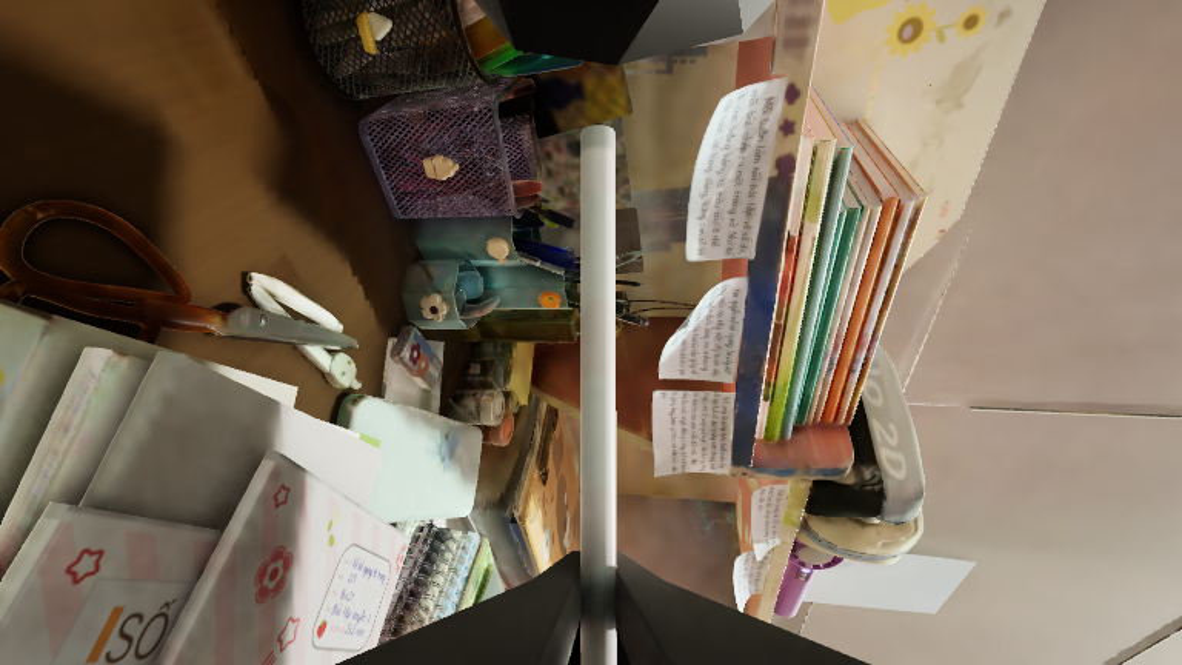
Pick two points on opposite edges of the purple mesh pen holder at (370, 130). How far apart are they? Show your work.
Actual span ≈ 12.5 cm
Edge pixels: (375, 171), (538, 143)
Span in pixels = √((538 − 375)² + (171 − 143)²) = 165 px
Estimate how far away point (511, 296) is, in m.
0.427
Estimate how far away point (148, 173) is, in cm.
20.0
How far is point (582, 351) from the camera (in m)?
0.087
